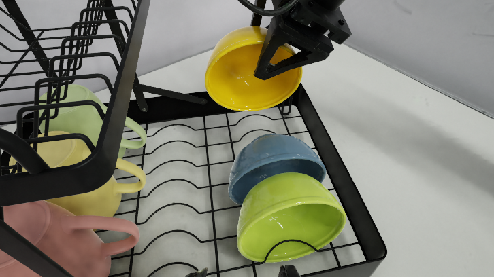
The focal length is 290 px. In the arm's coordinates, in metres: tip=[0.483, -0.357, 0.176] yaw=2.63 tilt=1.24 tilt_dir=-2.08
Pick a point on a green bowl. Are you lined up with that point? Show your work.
Green bowl: at (277, 216)
Going straight down, the gripper lands: below the image
Error right in the image ≈ 0.036 m
Error up in the image ≈ 0.134 m
Image right, in the arm's axes = (cos(yaw), sin(yaw)) = (cos(2.63), sin(2.63)) = (-0.872, 0.490)
Image up, in the arm's axes = (-sin(yaw), cos(yaw)) = (-0.490, -0.872)
Move = error right * image right + error up * image up = 0.036 * (-0.872, 0.490) + 0.134 * (-0.490, -0.872) = (-0.097, -0.099) m
New position = tip + move = (0.483, -0.357) + (-0.097, -0.099) = (0.386, -0.456) m
Length of the move = sqrt((-0.097)^2 + (-0.099)^2) = 0.139 m
Lined up (within 0.02 m)? 0.139 >= 0.02, so no
